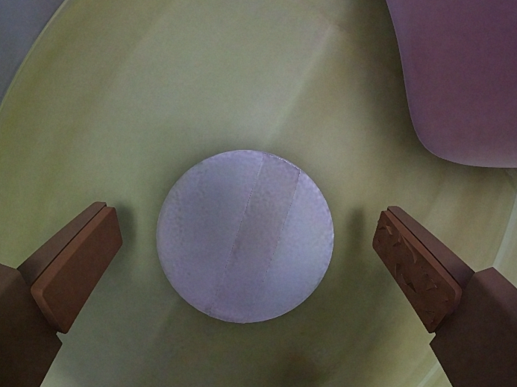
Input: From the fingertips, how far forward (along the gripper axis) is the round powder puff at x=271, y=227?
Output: 8 mm
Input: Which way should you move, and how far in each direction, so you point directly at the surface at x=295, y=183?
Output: right: 14 mm and up: 8 mm
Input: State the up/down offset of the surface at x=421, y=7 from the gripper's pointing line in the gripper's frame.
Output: up: 69 mm
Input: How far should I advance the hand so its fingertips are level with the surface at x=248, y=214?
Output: 9 mm
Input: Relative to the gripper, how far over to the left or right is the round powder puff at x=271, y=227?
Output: right: 7 mm
